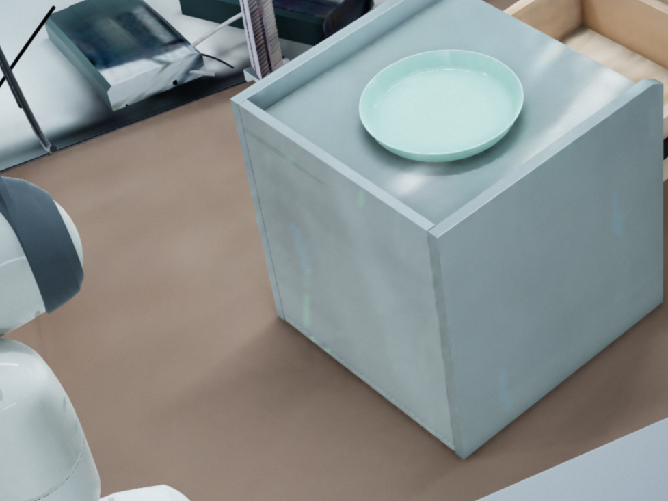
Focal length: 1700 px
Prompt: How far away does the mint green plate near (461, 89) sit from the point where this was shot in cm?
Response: 194 cm

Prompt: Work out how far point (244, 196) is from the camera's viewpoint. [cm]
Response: 237 cm

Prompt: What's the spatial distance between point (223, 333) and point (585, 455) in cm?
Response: 173 cm

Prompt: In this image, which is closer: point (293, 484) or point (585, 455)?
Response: point (585, 455)

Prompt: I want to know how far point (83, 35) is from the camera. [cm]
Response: 262 cm

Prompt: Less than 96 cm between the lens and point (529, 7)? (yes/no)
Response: no

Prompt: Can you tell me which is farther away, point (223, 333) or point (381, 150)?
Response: point (223, 333)

